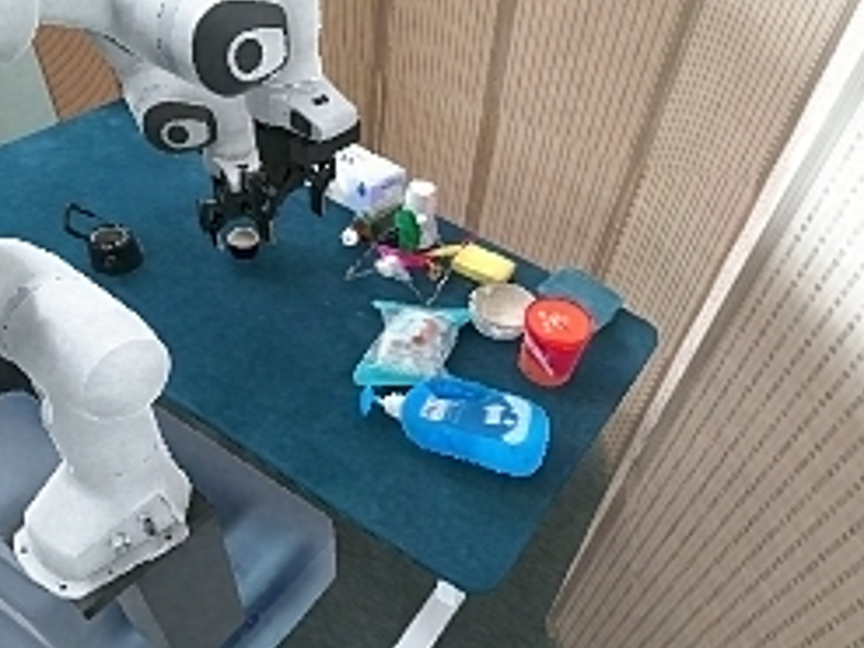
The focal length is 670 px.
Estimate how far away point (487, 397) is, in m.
1.10
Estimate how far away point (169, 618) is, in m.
1.04
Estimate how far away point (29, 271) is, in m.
0.64
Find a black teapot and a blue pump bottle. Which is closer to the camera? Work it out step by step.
Black teapot: pixel (120, 250), depth ≈ 121.7 cm
Blue pump bottle: pixel (491, 418), depth ≈ 105.3 cm
Depths: 105.3 < 121.7
Closer: blue pump bottle
